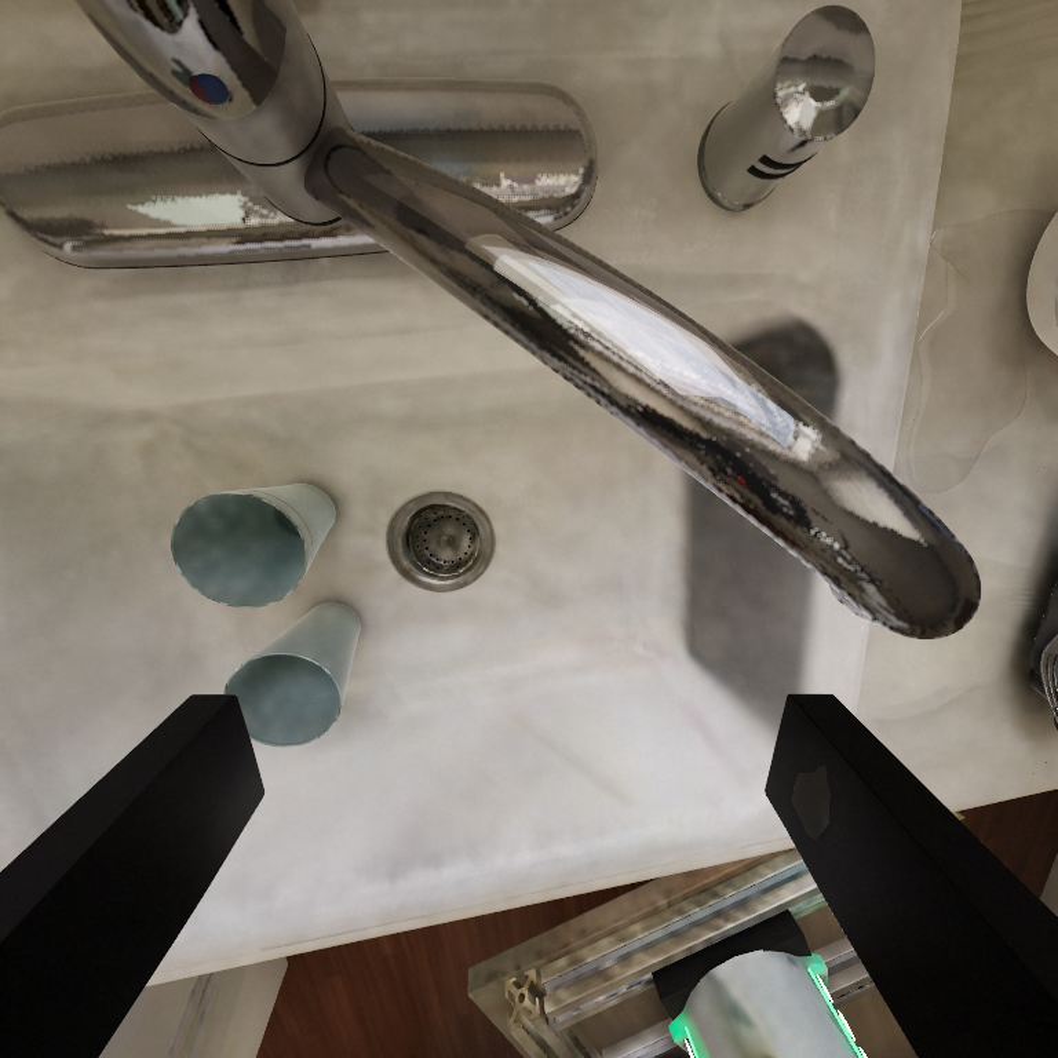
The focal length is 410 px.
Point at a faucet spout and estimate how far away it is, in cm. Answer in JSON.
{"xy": [798, 456], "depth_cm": 9.0}
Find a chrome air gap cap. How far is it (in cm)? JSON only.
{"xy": [750, 146], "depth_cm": 17.1}
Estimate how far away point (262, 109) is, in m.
0.113
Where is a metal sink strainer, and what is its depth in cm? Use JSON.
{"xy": [453, 539], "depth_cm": 47.3}
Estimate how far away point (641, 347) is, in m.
0.094
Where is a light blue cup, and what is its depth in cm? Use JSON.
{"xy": [291, 689], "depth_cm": 38.6}
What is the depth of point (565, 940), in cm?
48.8
